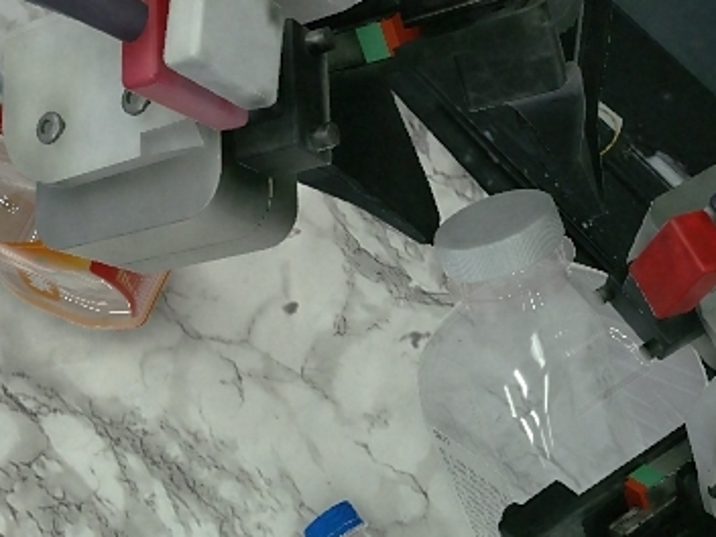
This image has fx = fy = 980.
Is the point at (214,82) or is the point at (310,310) the farther one from the camera? Reply in plain English.
=> Comparing the point at (214,82) with the point at (310,310), the object at greater depth is the point at (310,310).
What's the depth to the point at (295,133)? (Unit: inches) Reply in plain English.
=> The point at (295,133) has a depth from the camera of 6 inches.
I'm trying to tell which is farther from the camera, the point at (653,255) or the blue bottle cap seen at (312,533). Reply in plain English.
=> Out of the point at (653,255) and the blue bottle cap seen at (312,533), the one further from the camera is the blue bottle cap seen at (312,533).
Please verify whether the lens is less than 10 inches from the point at (399,367).
=> No
